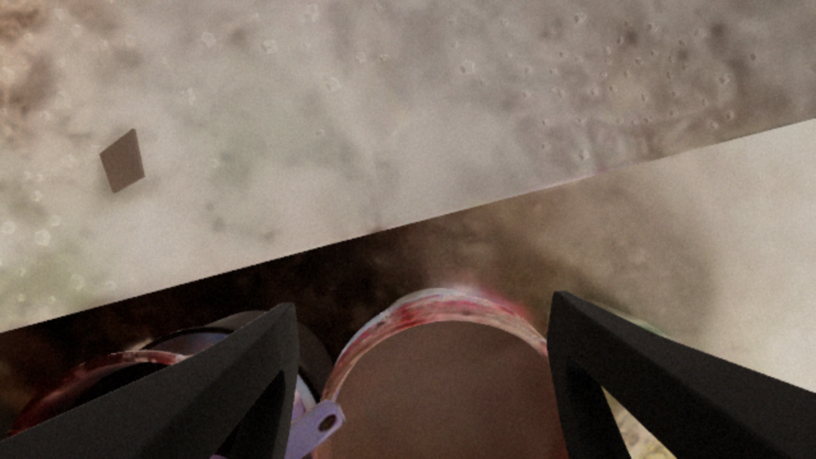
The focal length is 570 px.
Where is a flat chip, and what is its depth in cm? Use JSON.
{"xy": [117, 158], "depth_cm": 24.8}
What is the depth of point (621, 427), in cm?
73.7
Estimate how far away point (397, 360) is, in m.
0.694
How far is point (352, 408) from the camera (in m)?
0.699
